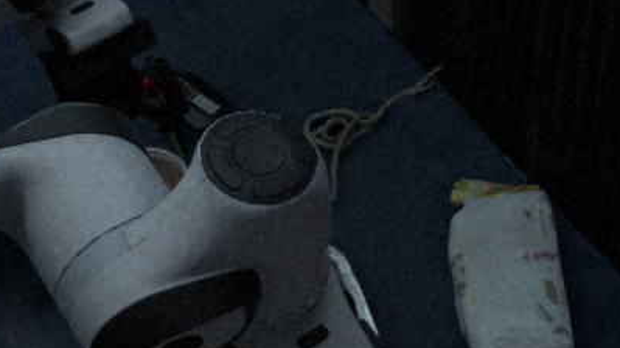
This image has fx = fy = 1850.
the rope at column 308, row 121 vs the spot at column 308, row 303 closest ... The spot at column 308, row 303.
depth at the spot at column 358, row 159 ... 1.9 m.
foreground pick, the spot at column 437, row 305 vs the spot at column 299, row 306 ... The spot at column 299, row 306.
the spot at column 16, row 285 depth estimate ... 1.8 m.
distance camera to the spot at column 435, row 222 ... 1.8 m.
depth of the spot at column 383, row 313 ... 1.8 m.
